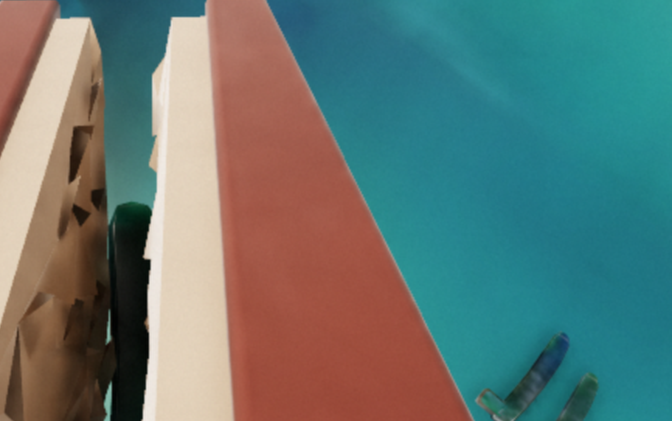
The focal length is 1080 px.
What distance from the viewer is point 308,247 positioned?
0.113 ft

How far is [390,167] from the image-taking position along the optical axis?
24.3cm

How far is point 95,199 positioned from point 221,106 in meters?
0.01

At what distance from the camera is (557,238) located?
0.24 m

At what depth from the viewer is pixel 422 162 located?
0.802ft

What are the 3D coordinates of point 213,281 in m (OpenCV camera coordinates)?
(-0.004, 0.002, 0.034)

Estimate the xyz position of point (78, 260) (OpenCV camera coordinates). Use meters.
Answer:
(-0.012, 0.002, 0.049)

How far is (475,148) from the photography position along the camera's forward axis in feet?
0.81

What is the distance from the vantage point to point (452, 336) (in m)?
0.24

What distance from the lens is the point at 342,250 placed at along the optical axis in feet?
0.11

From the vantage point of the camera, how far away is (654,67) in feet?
0.84

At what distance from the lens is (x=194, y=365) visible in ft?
0.10

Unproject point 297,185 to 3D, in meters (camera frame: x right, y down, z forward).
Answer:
(-0.001, -0.001, 0.039)

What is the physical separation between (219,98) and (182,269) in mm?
14
